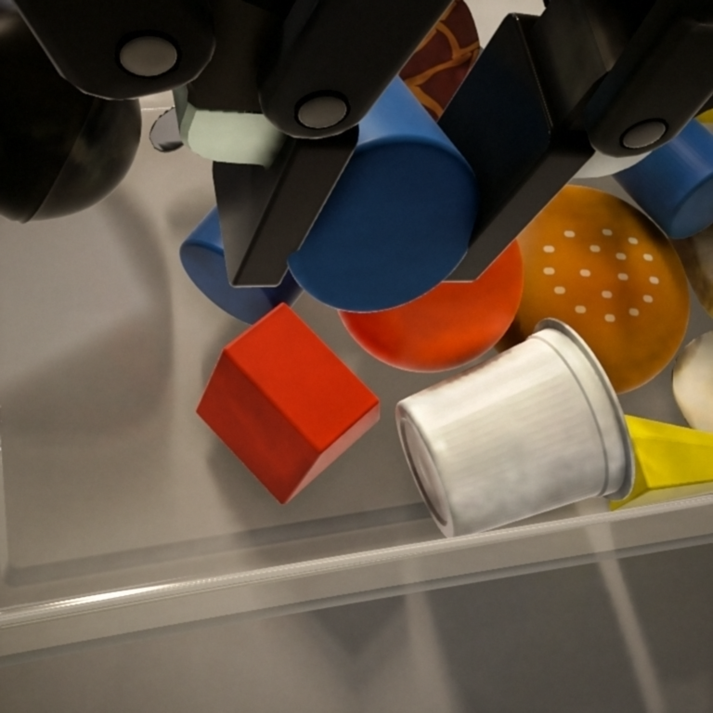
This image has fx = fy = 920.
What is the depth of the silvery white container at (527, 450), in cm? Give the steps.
Physical size ~ 4.0 cm
Edge pixels: (484, 361), (544, 511)
Apparent size = sqrt((544 - 484)**2 + (511 - 361)**2) = 162 px
Depth = focal length * physical size / apparent size = 920 * 4.0 / 162 = 22.7 cm
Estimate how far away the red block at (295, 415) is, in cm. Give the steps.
Physical size ~ 4.1 cm
Edge pixels: (229, 343), (335, 458)
Apparent size = sqrt((335 - 229)**2 + (458 - 343)**2) = 156 px
Depth = focal length * physical size / apparent size = 920 * 4.1 / 156 = 24.2 cm
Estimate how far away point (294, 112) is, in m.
0.09
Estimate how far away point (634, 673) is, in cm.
24.6
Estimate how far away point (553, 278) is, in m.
0.26
